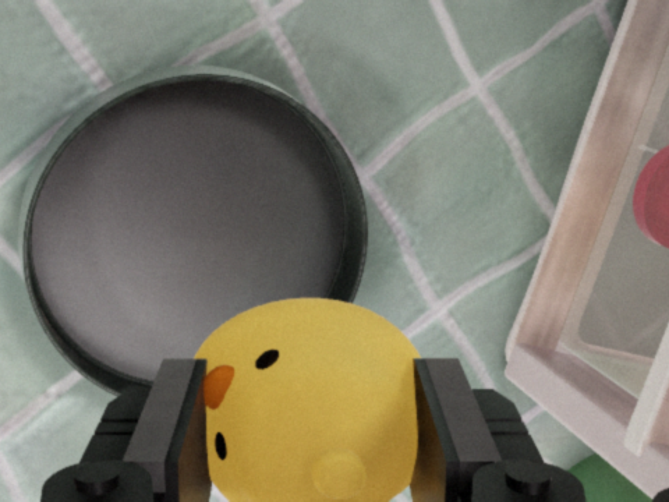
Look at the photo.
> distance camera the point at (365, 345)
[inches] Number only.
5.8
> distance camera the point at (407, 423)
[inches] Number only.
5.7
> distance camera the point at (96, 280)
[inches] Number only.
9.6
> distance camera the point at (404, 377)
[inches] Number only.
5.9
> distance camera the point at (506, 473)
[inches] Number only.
4.4
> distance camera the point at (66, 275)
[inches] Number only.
9.5
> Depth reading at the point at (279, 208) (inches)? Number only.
10.0
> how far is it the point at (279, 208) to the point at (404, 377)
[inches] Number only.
4.3
